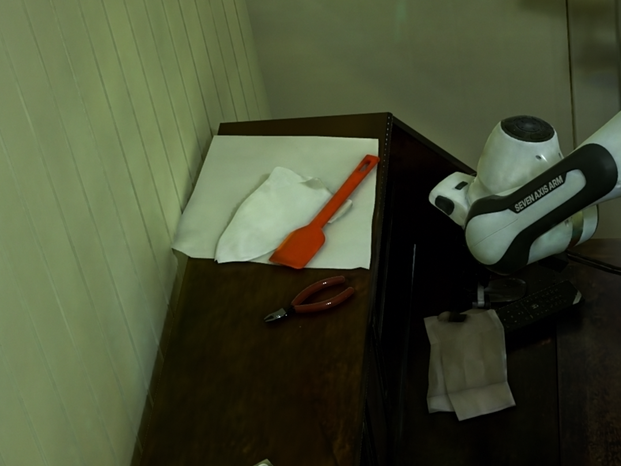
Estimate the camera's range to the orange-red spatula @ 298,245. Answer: 218 cm
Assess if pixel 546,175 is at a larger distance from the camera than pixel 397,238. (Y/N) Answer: N
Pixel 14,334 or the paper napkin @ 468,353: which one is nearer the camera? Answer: pixel 14,334
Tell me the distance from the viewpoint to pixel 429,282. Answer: 248 cm
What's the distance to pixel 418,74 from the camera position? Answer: 289 cm
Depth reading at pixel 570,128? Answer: 293 cm
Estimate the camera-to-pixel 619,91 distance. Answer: 285 cm
